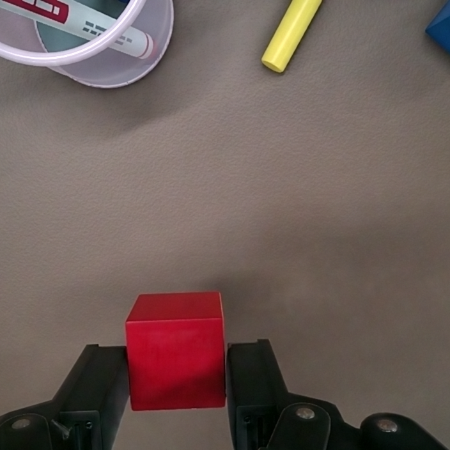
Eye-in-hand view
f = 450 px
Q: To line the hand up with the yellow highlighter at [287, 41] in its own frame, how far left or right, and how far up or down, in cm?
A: right: 5.6, then up: 14.1
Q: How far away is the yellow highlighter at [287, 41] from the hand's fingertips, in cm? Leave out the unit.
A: 18.3
